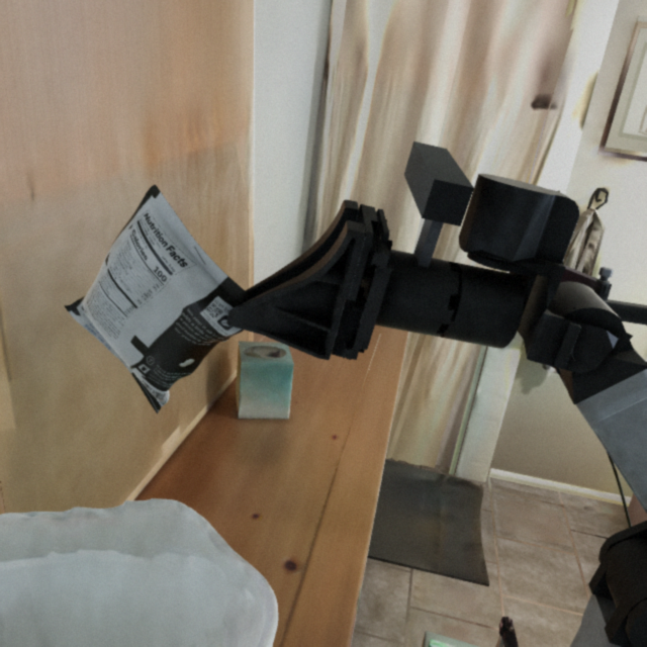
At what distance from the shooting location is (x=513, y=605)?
2043 mm

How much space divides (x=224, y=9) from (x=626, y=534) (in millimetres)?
1080

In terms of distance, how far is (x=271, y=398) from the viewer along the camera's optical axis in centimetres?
126.2

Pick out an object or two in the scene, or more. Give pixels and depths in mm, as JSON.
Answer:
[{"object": "snack packet", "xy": [150, 332], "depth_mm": 471}, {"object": "teal tissue box", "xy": [259, 385], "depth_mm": 1246}]

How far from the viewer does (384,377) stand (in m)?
1.539

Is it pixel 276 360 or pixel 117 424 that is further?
pixel 276 360

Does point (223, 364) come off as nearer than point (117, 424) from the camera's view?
No

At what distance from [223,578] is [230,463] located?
2.192 ft

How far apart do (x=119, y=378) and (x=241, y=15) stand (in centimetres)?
78.7

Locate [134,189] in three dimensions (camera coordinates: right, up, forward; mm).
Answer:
(-274, 195, 877)

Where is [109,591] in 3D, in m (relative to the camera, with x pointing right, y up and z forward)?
(-0.176, -0.221, 0.496)

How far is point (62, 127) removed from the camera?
69.8 centimetres

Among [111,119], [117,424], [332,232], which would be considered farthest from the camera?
[117,424]

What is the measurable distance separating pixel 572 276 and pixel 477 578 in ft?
5.145

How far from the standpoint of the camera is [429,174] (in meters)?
0.372

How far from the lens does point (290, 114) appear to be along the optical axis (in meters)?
1.967

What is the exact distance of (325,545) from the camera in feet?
3.076

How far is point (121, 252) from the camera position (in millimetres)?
453
